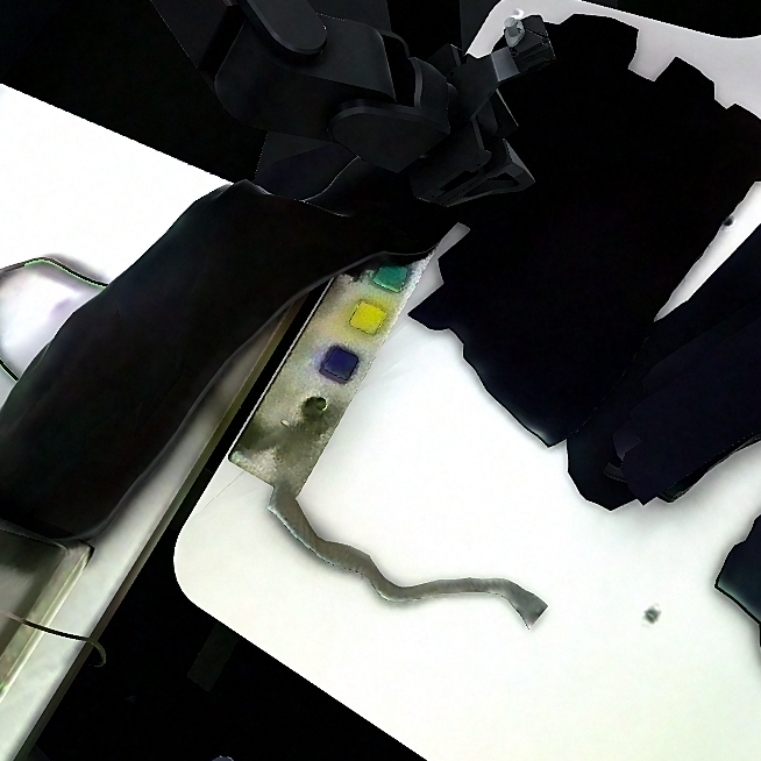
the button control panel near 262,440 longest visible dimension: 23.2 cm
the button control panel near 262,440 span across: 7.1 cm
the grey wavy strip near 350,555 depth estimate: 65.2 cm
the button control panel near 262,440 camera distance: 71.1 cm
